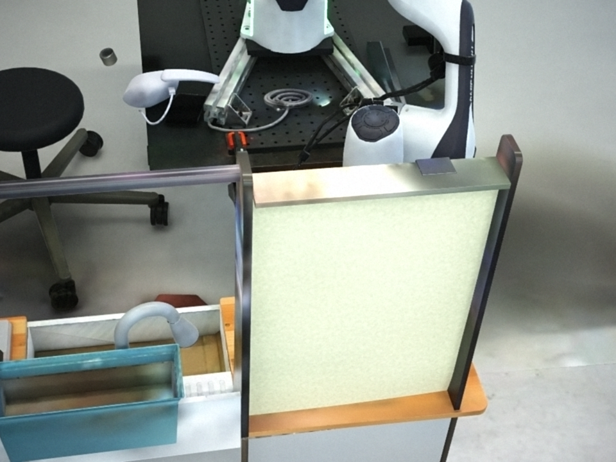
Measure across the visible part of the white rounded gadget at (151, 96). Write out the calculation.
Actual size ≈ 15.7 cm
Opposite edges: (122, 97), (206, 96)
Size in pixels = √((206 − 122)² + (97 − 96)²) = 84 px
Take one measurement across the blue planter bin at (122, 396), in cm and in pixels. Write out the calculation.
Actual size ≈ 14.3 cm
Opposite edges: (78, 353), (89, 453)
Size in pixels = √((89 − 78)² + (453 − 353)²) = 101 px
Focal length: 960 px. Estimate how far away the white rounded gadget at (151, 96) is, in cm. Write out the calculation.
Distance from the camera = focal length × actual size / size in pixels = 960 × 15.7 / 84 = 179.4 cm
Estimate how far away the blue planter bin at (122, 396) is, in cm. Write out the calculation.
Distance from the camera = focal length × actual size / size in pixels = 960 × 14.3 / 101 = 135.9 cm
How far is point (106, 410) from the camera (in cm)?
129.1
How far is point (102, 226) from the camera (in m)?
2.596
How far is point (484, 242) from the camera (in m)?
1.300
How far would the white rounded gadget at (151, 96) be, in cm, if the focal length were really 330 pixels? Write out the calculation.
Distance from the camera = focal length × actual size / size in pixels = 330 × 15.7 / 84 = 61.7 cm
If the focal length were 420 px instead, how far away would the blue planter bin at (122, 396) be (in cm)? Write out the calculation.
Distance from the camera = focal length × actual size / size in pixels = 420 × 14.3 / 101 = 59.5 cm
